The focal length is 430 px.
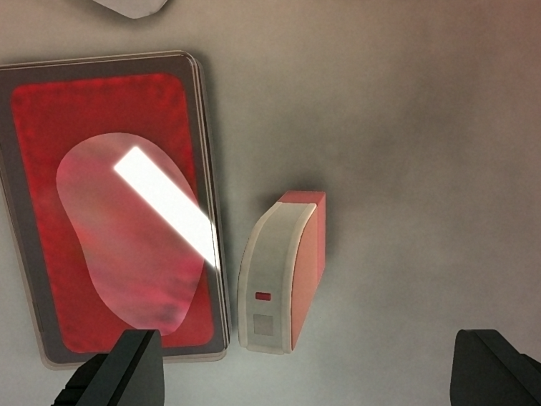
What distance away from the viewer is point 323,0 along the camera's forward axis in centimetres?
16.0

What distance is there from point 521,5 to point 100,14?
0.521ft

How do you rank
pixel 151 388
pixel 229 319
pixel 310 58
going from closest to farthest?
pixel 151 388 < pixel 310 58 < pixel 229 319

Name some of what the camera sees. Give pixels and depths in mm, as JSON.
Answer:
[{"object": "small curved block", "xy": [285, 299], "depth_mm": 115}]

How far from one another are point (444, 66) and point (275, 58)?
66 mm

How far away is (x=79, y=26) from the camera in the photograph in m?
0.163

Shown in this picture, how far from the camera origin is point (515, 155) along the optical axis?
17.4 centimetres

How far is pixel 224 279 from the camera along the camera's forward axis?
7.03 inches

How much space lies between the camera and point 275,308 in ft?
0.383

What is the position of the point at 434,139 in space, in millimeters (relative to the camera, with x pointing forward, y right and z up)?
(172, 66, 26)

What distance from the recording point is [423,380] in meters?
0.200

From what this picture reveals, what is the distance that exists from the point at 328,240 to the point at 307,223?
0.051 m

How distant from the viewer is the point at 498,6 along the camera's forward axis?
0.525 feet

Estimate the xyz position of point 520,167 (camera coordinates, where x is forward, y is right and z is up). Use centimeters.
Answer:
(17.5, 10.3, 1.5)

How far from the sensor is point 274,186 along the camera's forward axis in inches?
6.99

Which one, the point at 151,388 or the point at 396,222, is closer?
the point at 151,388

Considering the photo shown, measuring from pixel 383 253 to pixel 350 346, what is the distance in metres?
0.047

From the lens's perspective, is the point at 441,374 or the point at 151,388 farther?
the point at 441,374
